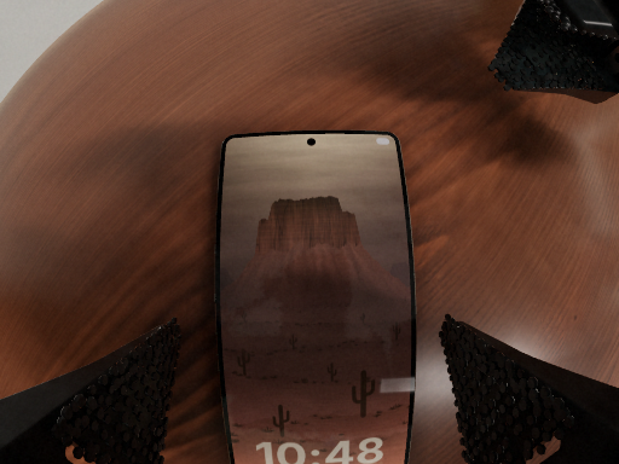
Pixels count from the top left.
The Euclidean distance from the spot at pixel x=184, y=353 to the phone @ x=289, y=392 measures 4.8 cm.
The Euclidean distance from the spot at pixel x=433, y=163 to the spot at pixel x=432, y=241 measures 3.7 cm.
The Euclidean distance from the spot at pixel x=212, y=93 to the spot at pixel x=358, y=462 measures 18.7 cm.
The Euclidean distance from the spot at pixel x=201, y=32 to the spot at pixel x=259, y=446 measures 22.7 cm.
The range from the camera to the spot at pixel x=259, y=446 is 8.7 cm.
